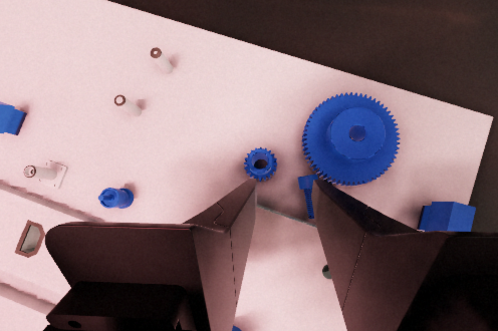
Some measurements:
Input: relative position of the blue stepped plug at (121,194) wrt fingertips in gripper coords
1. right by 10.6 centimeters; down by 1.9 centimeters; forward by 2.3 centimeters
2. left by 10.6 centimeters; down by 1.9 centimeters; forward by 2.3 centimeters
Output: 2. left by 10.6 centimeters; down by 1.9 centimeters; forward by 2.3 centimeters
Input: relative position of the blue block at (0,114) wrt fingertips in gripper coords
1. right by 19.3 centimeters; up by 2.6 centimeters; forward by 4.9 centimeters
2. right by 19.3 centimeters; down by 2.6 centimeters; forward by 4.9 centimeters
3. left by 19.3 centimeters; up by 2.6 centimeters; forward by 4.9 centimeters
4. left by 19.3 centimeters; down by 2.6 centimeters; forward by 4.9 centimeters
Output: 3. left by 19.3 centimeters; up by 2.6 centimeters; forward by 4.9 centimeters
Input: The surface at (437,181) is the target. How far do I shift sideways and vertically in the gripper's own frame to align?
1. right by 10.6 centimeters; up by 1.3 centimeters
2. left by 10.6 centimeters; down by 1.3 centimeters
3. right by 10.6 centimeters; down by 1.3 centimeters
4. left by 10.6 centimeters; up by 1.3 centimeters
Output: 3. right by 10.6 centimeters; down by 1.3 centimeters
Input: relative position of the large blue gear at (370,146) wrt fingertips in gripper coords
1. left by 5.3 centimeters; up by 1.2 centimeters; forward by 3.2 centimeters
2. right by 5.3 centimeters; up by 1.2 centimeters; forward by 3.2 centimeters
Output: 2. right by 5.3 centimeters; up by 1.2 centimeters; forward by 3.2 centimeters
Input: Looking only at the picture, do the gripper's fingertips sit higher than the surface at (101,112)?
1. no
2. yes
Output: 1. no
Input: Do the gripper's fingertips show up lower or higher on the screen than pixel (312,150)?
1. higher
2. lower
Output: 2. lower
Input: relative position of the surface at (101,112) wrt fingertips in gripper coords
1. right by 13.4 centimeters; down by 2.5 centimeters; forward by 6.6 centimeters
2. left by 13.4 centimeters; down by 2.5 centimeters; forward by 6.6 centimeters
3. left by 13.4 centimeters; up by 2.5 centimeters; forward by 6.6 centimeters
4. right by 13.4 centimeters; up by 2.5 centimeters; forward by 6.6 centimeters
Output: 3. left by 13.4 centimeters; up by 2.5 centimeters; forward by 6.6 centimeters
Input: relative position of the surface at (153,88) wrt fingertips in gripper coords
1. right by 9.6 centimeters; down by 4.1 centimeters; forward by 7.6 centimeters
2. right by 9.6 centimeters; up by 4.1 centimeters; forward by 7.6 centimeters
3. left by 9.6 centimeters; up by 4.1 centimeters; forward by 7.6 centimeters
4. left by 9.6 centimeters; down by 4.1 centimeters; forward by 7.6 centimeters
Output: 3. left by 9.6 centimeters; up by 4.1 centimeters; forward by 7.6 centimeters
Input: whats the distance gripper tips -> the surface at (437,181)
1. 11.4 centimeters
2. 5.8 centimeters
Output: 1. 11.4 centimeters
